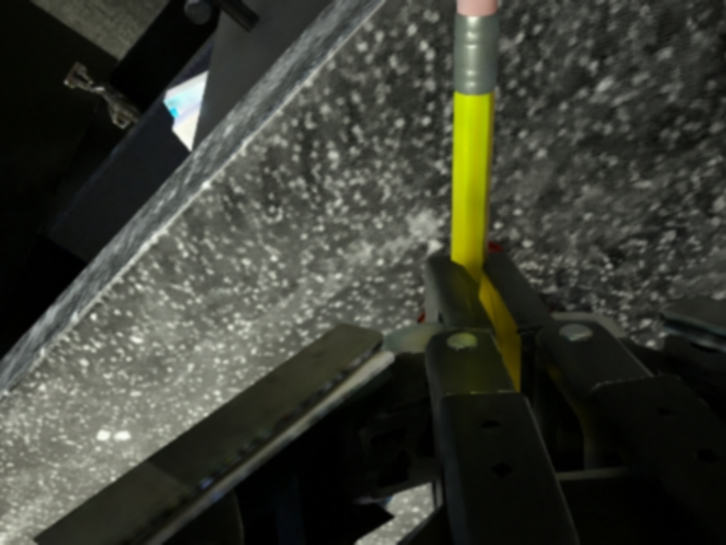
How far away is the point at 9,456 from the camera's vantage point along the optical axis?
0.991 feet

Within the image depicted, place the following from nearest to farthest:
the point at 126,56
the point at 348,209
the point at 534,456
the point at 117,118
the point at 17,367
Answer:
the point at 534,456, the point at 348,209, the point at 17,367, the point at 117,118, the point at 126,56

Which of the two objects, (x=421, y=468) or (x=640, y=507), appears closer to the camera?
(x=640, y=507)

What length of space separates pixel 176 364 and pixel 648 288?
165 millimetres

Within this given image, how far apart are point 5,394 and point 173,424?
6.2 centimetres

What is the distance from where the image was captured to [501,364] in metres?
0.121

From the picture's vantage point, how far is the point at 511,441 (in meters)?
0.095

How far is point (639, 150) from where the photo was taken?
24.1 centimetres

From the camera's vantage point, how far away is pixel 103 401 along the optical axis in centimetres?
28.8

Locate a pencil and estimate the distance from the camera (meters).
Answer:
(471, 85), 0.141 meters

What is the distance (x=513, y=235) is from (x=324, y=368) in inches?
6.09

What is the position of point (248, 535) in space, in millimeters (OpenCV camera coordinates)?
(-16, 37, 110)

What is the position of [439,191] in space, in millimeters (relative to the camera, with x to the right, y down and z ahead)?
(23, -25, 244)

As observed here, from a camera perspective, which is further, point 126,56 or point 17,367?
point 126,56

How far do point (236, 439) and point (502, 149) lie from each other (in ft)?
0.527

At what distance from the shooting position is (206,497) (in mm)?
92

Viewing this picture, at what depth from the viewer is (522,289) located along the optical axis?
15.1cm

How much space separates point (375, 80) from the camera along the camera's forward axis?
221 mm
